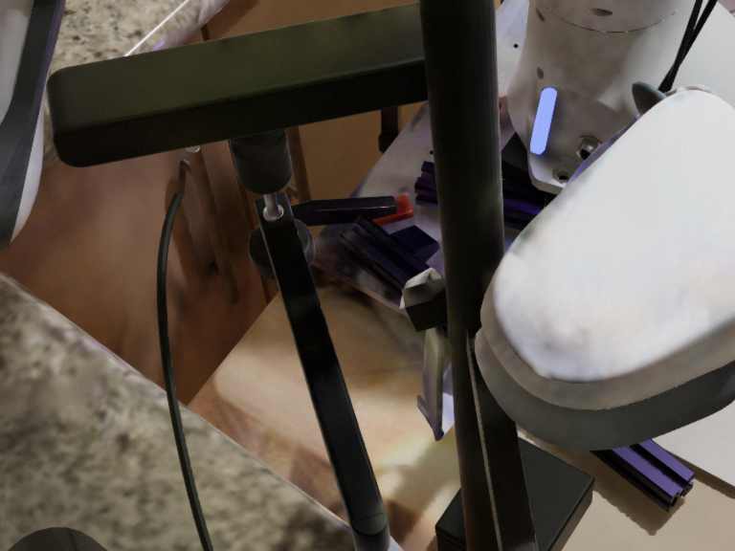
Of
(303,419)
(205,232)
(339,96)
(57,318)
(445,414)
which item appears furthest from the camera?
(205,232)

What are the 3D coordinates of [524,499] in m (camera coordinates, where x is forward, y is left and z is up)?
(0.774, -0.072, -0.103)

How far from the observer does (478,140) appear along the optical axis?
702 mm

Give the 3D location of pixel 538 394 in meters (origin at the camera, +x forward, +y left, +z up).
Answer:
(0.737, -0.075, -0.052)

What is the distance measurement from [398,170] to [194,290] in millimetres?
310

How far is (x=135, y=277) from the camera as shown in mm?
1416

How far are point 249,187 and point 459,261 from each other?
103 mm

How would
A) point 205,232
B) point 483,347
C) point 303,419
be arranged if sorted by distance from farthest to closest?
point 205,232 → point 303,419 → point 483,347

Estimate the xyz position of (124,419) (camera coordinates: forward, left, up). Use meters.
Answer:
(1.055, 0.152, -0.090)

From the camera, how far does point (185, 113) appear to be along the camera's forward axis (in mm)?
694

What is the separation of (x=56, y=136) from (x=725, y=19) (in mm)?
600

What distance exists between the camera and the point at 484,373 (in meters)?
0.779

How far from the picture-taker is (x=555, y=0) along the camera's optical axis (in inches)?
43.04

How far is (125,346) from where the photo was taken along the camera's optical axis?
1465 mm

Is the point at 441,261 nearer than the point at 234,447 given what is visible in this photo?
No

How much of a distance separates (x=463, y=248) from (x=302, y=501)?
0.302m

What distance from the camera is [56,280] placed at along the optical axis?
1322 mm

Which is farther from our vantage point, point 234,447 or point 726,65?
point 726,65

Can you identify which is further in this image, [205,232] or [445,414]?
[205,232]

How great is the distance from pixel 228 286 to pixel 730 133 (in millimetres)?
777

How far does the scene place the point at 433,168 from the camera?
4.069 ft

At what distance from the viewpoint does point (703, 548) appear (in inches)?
43.58
